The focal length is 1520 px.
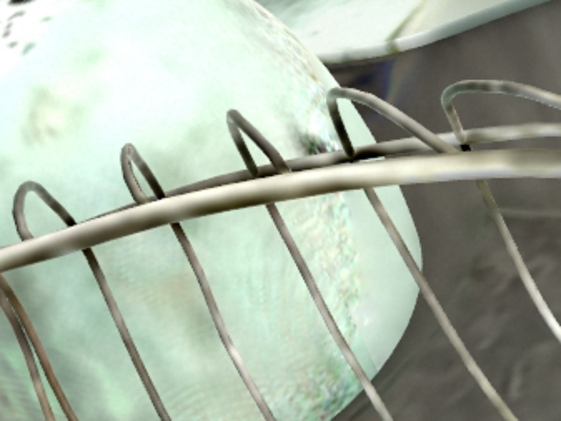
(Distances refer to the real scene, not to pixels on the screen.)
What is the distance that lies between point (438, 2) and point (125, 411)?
0.584 ft

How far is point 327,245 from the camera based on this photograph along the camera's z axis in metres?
0.331

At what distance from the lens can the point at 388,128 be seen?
418 millimetres

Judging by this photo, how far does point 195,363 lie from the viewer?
323mm

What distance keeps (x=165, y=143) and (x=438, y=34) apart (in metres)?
0.152

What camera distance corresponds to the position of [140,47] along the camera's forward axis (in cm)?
31.3

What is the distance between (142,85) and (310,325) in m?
0.065

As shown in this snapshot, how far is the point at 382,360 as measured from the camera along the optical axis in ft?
1.149

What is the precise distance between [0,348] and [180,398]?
4.1 cm

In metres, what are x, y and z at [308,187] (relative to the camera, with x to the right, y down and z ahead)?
(0.004, -0.003, 0.213)

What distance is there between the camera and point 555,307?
1.134 ft

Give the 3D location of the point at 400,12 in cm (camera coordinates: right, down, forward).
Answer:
(3.6, -5.9, 45.1)

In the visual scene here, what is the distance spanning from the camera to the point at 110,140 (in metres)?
0.308

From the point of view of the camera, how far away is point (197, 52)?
1.040 feet

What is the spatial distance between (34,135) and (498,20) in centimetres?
17.6

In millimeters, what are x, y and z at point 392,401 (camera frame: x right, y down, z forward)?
(25, 43, 342)

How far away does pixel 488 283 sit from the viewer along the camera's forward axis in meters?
0.359
